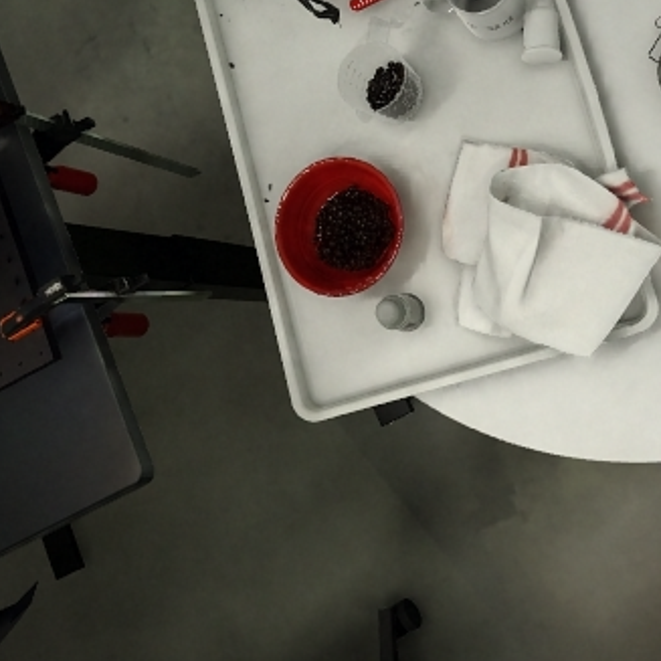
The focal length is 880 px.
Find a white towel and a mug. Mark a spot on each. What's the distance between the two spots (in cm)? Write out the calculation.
White towel: pixel (512, 219), depth ≈ 91.9 cm
Mug: pixel (494, 11), depth ≈ 94.2 cm
Gap across the image ≈ 22.6 cm
Depth gap = 94.2 - 91.9 = 2.3 cm
Total distance = √(gap across the image² + depth gap²) = √(22.6² + 2.3²) = 22.7 cm
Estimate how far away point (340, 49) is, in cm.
108.9
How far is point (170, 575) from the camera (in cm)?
192.7
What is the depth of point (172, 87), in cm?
201.0
